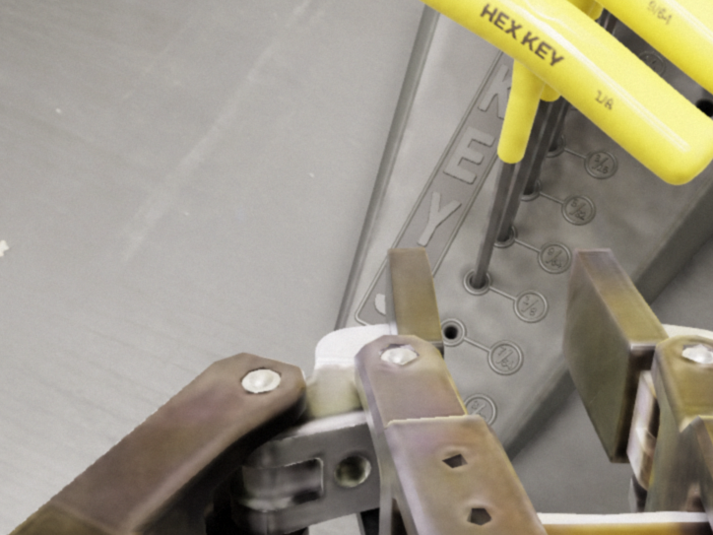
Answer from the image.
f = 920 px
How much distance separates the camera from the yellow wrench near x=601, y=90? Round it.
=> 16 cm.
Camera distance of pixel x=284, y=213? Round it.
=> 29 cm.
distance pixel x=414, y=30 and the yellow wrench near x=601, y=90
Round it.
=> 18 cm.
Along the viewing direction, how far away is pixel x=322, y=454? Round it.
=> 12 cm.
